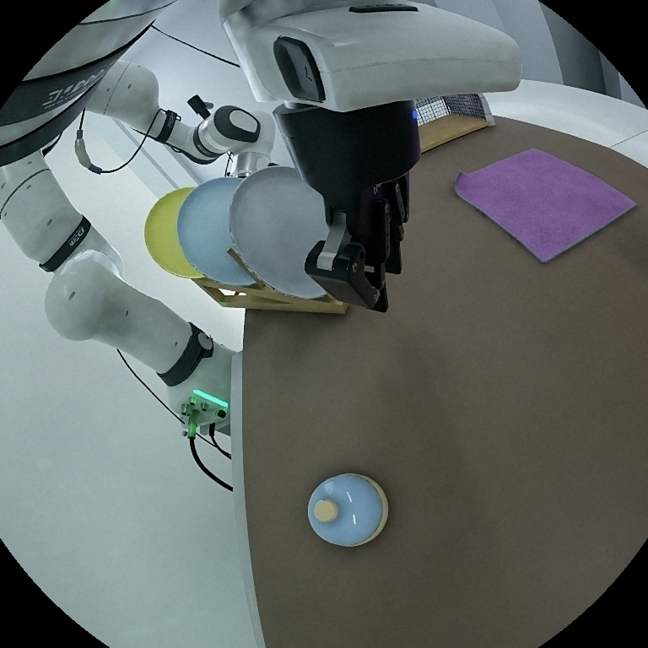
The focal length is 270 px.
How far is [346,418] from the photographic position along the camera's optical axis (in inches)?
9.91

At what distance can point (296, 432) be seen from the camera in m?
0.270

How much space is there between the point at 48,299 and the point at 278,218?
0.315 metres

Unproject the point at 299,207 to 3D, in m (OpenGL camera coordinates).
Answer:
(-0.033, 0.157, -0.335)

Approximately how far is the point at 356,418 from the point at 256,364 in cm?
17.8

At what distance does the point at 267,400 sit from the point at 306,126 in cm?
29.2

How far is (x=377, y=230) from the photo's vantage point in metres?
0.156

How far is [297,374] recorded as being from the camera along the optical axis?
0.318 m

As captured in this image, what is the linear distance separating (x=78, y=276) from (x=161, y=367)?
21.6 cm

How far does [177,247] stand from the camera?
0.411 meters

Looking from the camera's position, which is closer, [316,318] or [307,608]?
[307,608]

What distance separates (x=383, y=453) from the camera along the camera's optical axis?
0.696 feet

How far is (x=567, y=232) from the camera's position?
215mm

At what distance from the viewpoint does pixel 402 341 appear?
10.63 inches

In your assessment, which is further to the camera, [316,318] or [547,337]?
[316,318]

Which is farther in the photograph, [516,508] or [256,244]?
[256,244]

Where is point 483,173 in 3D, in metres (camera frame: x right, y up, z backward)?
(0.274, 0.260, -0.354)

